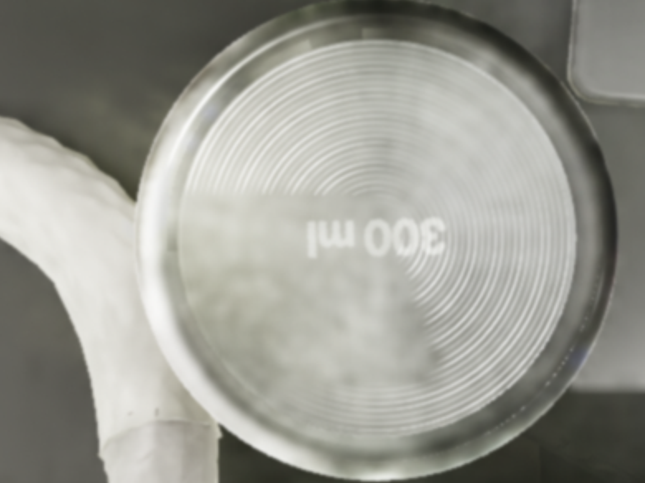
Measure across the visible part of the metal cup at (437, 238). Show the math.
True size: about 5.5 cm
Endpoints: (133, 238), (618, 238)
Apparent size = 618 - 133 = 485 px
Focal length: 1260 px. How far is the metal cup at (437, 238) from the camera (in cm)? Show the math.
Depth = focal length * true size / apparent size = 1260 * 5.5 / 485 = 14.3 cm
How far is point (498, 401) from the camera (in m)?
0.144
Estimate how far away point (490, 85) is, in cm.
14.5
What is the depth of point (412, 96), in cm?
14.6
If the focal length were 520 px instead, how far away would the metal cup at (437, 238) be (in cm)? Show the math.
Depth = focal length * true size / apparent size = 520 * 5.5 / 485 = 5.9 cm
